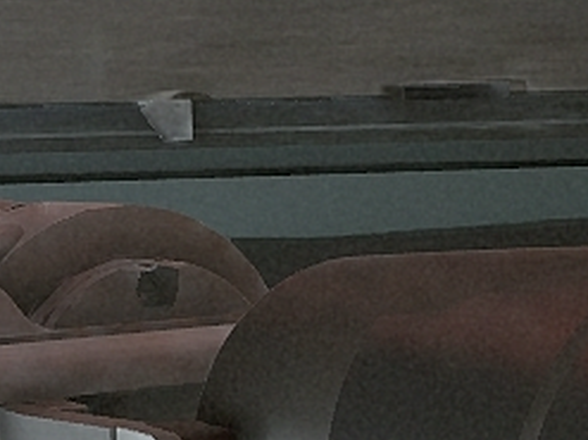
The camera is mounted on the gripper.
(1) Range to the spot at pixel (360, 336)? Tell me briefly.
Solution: The camera sees the spot at pixel (360, 336) at a depth of 31.7 centimetres.
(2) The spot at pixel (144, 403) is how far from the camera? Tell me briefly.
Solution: From the viewpoint of this photo, the spot at pixel (144, 403) is 39.0 centimetres away.
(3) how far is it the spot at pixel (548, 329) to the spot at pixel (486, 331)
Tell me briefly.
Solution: The spot at pixel (548, 329) and the spot at pixel (486, 331) are 1.5 centimetres apart.
